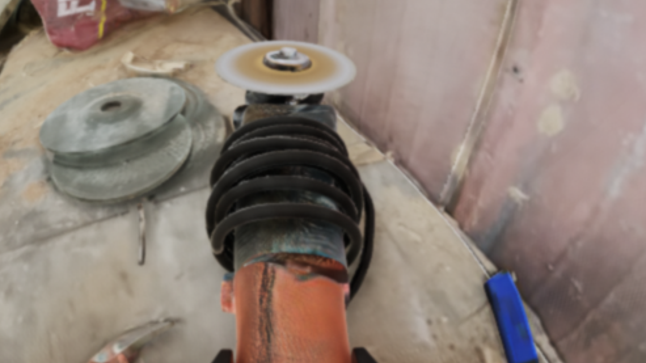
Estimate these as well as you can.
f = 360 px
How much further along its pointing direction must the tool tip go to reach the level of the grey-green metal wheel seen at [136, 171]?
15.3 cm

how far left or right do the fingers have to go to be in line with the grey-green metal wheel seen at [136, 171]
10.5 cm left

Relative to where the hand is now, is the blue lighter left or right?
Right

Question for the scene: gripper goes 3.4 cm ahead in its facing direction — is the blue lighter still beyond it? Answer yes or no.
Yes

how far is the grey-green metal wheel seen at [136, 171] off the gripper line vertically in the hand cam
1.5 cm up

